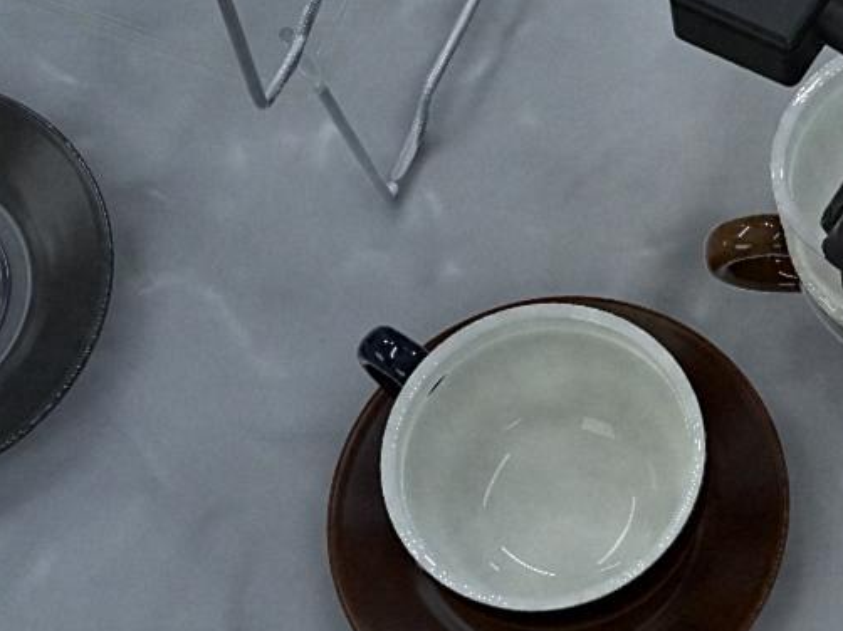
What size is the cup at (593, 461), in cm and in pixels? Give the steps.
Real span ~ 10.6 cm
Opposite edges: (382, 490), (710, 446)
Apparent span = sqrt((710 - 382)**2 + (490 - 446)**2) = 331 px
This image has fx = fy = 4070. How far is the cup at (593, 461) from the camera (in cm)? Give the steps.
Distance from the camera = focal length * real span / apparent span = 4070 * 10.6 / 331 = 130.3 cm
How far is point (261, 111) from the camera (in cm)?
127.6
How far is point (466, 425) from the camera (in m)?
1.347
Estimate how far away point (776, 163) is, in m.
1.305
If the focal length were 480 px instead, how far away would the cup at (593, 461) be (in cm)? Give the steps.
Distance from the camera = focal length * real span / apparent span = 480 * 10.6 / 331 = 15.4 cm
